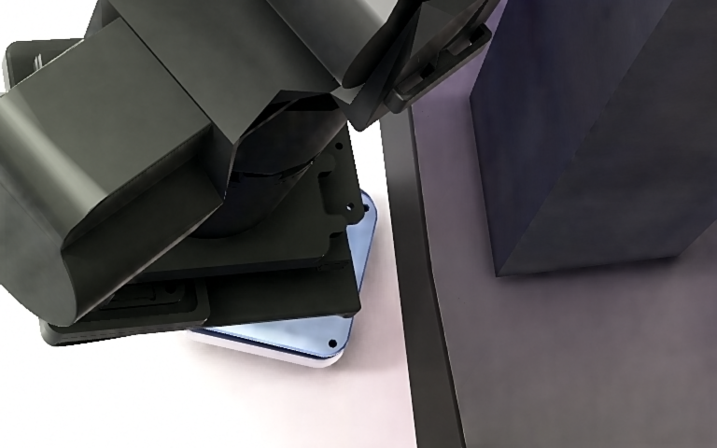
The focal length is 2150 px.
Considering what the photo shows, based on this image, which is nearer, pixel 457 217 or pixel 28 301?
pixel 28 301

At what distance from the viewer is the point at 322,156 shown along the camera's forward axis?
66.1cm

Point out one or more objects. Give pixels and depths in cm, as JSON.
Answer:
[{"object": "square case", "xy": [238, 343], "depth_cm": 81.8}]

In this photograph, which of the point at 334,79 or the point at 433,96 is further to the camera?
the point at 433,96

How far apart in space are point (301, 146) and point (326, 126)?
12 millimetres

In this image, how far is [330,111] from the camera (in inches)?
21.68

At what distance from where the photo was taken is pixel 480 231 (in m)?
1.607

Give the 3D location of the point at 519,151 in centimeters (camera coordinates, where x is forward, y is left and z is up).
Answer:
(142.1, -10.7, 4.8)

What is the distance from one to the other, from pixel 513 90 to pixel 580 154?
0.194 meters

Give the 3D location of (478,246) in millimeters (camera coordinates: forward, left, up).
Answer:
(1605, -90, -17)

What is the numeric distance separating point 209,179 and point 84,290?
4.3 cm

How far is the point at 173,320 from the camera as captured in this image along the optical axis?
0.646 m

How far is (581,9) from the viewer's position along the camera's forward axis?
116.1 centimetres

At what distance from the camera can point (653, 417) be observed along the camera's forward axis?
158.5cm

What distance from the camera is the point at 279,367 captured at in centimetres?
84.0

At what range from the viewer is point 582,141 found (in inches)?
47.30

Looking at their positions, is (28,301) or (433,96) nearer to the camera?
(28,301)

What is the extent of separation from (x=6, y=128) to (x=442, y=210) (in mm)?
1114
